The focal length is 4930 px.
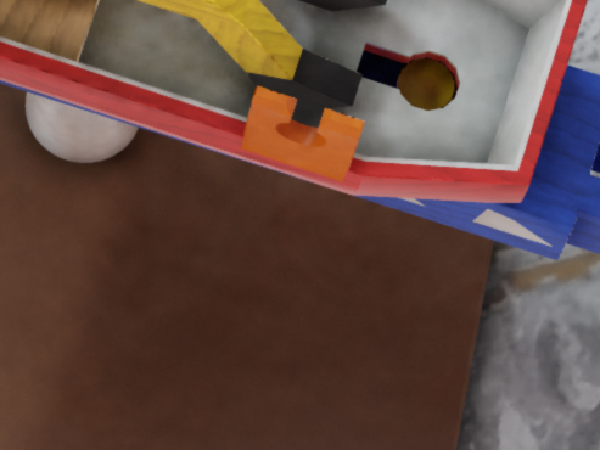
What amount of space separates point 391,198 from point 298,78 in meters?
0.056

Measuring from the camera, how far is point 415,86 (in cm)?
101.5

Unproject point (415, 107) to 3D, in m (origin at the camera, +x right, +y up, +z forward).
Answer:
(0.024, 0.024, 1.006)

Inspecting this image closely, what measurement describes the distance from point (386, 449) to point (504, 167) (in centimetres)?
11.9

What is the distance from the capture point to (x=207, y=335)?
3.544 feet

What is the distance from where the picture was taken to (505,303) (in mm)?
1100

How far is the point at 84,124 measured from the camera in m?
1.064

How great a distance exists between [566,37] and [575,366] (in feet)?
0.433

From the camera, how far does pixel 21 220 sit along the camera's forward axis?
108.4cm

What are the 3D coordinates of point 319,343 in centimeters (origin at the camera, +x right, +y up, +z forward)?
(0.4, -2.6, 108.2)

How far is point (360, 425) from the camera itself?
1.077 m

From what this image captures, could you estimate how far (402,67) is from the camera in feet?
3.362

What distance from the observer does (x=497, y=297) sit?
1100 millimetres

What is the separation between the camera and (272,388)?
3.536 feet

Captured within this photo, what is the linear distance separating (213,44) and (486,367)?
0.417ft

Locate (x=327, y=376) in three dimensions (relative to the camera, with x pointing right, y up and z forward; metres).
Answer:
(0.006, -0.033, 1.080)
